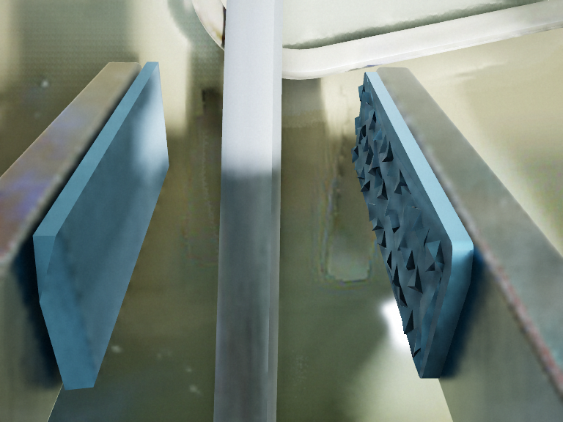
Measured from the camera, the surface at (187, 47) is 13.4 cm away.
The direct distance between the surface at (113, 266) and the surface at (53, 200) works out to 1.4 cm.
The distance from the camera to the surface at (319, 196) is 13.6 cm.
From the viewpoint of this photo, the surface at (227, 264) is 8.7 cm away.
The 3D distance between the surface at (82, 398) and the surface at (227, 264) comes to 7.6 cm.
